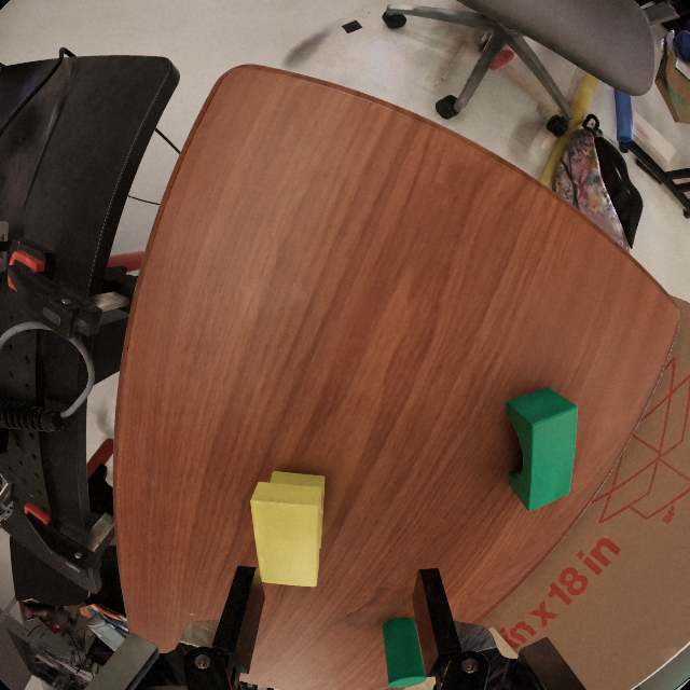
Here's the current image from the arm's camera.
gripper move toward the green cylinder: 43 millimetres to the right / 164 millimetres down / 39 millimetres forward
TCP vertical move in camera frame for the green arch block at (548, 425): Up
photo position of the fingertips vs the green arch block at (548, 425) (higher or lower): Lower
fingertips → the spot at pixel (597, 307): 191 millimetres
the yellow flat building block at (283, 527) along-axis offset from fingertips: 23 millimetres
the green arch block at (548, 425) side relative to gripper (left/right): Right
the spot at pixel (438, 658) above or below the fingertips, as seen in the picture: Below
